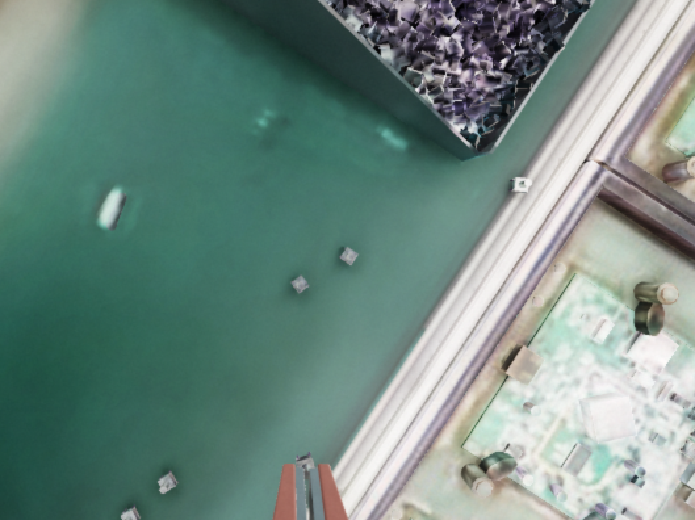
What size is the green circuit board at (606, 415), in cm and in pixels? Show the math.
True size ≈ 10.2 cm
Edge pixels: (510, 353), (686, 467)
Size in pixels = sqrt((686 - 510)^2 + (467 - 353)^2) = 210 px
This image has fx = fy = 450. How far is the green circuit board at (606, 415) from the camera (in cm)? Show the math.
Distance from the camera = focal length * true size / size in pixels = 450 * 10.2 / 210 = 21.9 cm
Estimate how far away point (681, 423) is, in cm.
21.3
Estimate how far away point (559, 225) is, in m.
0.203
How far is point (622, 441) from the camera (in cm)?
21.4
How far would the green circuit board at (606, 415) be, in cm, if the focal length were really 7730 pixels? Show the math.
Distance from the camera = focal length * true size / size in pixels = 7730 * 10.2 / 210 = 375.5 cm
